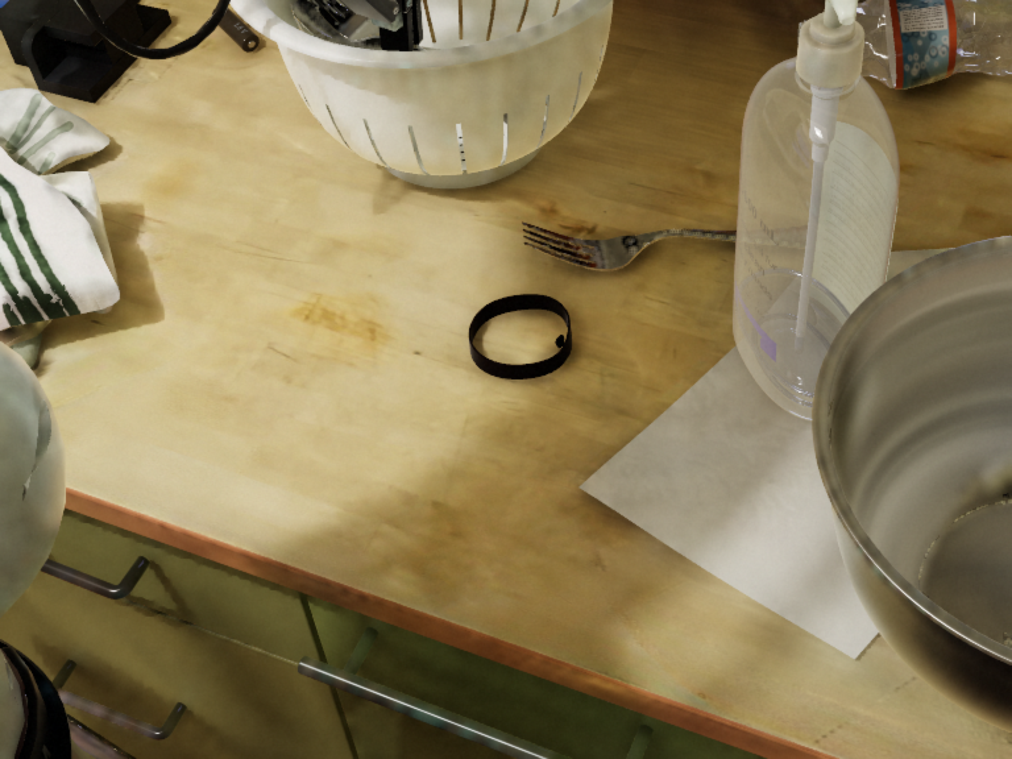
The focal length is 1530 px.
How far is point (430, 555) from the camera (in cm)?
81.7
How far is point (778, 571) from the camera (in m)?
0.793
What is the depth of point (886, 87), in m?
1.038
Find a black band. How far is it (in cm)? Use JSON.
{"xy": [564, 355], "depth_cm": 89.4}
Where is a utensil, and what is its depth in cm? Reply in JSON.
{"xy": [609, 254], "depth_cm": 94.9}
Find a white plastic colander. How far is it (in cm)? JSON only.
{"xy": [471, 77], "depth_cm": 87.7}
